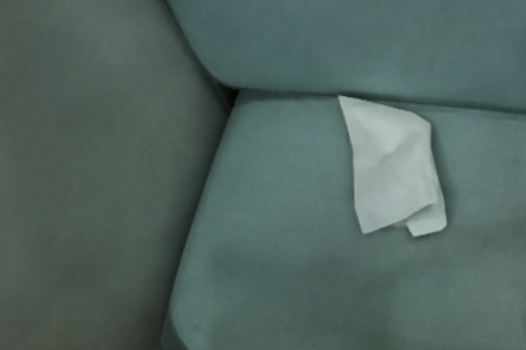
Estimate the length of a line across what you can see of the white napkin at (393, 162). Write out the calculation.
Actual size ≈ 9.2 cm
Edge pixels: (354, 169), (432, 157)
Apparent size = √((432 − 354)² + (169 − 157)²) = 79 px
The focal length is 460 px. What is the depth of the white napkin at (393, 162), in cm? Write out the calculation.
Distance = focal length × actual size ÷ apparent size = 460 × 9.2 ÷ 79 = 53.6 cm
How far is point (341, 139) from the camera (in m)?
0.580
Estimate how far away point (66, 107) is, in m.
0.395
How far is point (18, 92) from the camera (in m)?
0.335
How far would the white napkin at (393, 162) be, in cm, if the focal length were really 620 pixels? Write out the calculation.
Distance = focal length × actual size ÷ apparent size = 620 × 9.2 ÷ 79 = 72.2 cm
